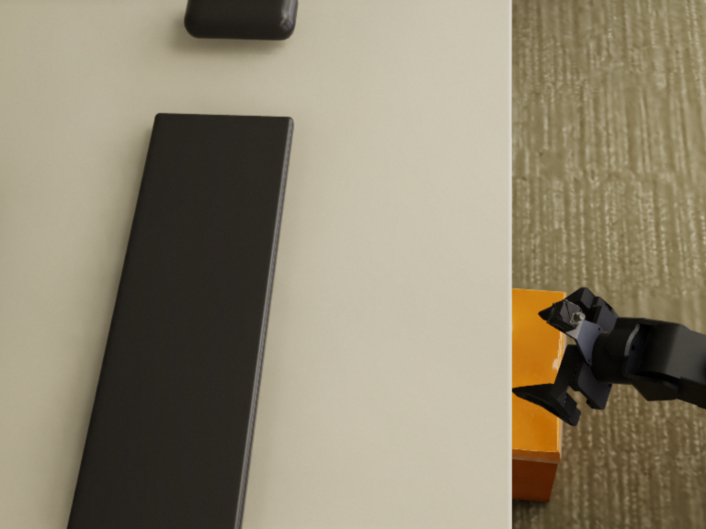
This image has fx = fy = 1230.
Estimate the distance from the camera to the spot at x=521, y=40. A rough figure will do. 223 cm
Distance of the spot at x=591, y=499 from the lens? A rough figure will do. 173 cm
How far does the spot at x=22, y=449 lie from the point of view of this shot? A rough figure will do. 96 cm
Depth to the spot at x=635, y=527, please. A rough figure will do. 170 cm
